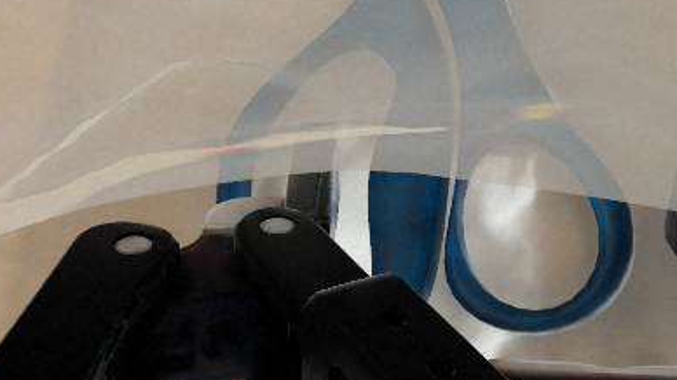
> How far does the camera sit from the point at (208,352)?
4.5 inches
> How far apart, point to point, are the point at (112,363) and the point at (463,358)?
1.5 inches
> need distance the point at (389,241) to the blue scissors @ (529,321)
1.2 inches
